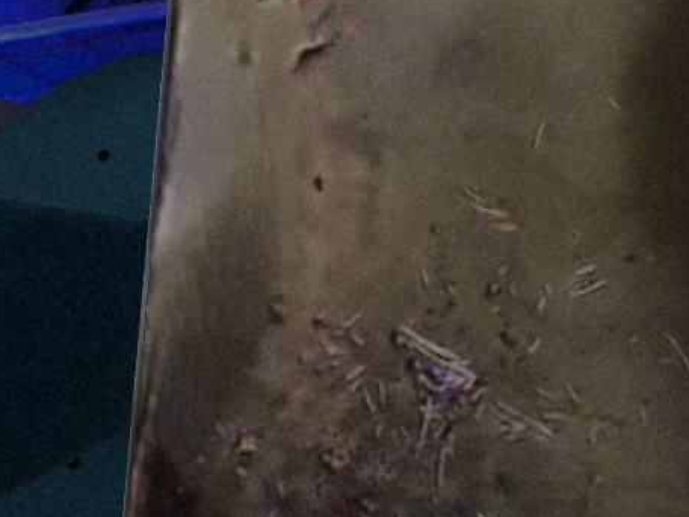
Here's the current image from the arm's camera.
camera to the spot at [88, 469] distance pls
Use m. Approximately 0.667 meters
Which has the lower depth value, the spot at [82, 513] or the spot at [41, 2]? The spot at [82, 513]
What's the distance from my viewpoint to the spot at [94, 173], in m? Approximately 0.669 meters
Please report the distance between the lens and the spot at [105, 97]. Use m. Approximately 0.669 meters
